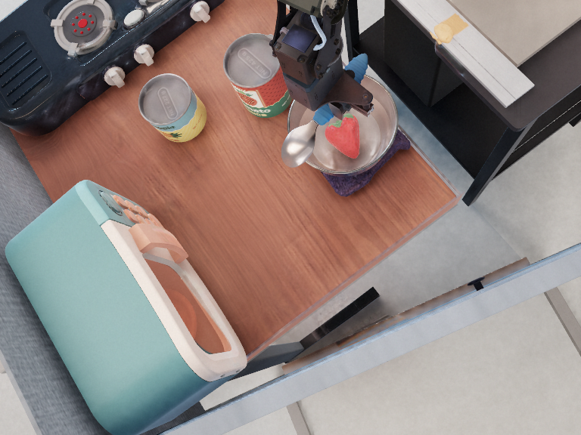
the spoon located at x=298, y=154 distance to camera:
49 cm
distance from camera to the red strawberry located at x=348, y=142:
53 cm
the spot at pixel x=346, y=424 to the spot at pixel x=133, y=192 depth separation:
56 cm
